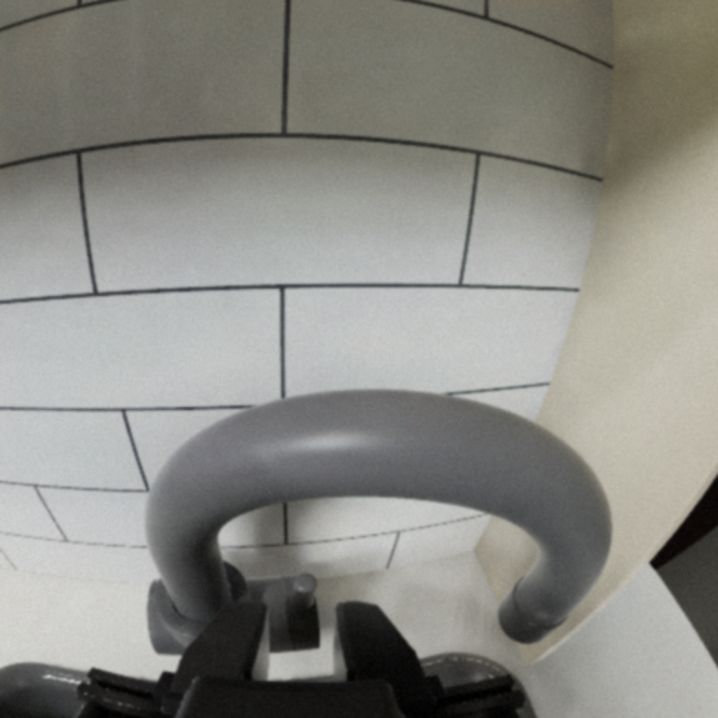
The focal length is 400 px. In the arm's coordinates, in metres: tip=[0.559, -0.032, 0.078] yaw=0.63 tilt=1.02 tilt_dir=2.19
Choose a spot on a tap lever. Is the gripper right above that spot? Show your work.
Tap lever: at (302, 634)
Where the gripper would land: (302, 673)
Offset right in the image ~ 0.001 m
Offset up in the image ~ 0.006 m
Image right, in the arm's axes = (cos(yaw), sin(yaw)) = (cos(0.63), sin(0.63)) = (0.808, 0.589)
Image up, in the arm's axes = (-sin(yaw), cos(yaw)) = (-0.589, 0.808)
Move = offset right * image right + offset up * image up = 0.001 * (0.808, 0.589) + 0.006 * (-0.589, 0.808) = (-0.003, 0.005) m
New position = tip + move = (0.559, -0.032) + (-0.003, 0.005) = (0.556, -0.027) m
Distance to move = sqrt((-0.003)**2 + 0.005**2) = 0.006 m
Lined up (within 0.02 m)? 0.006 < 0.02, so yes
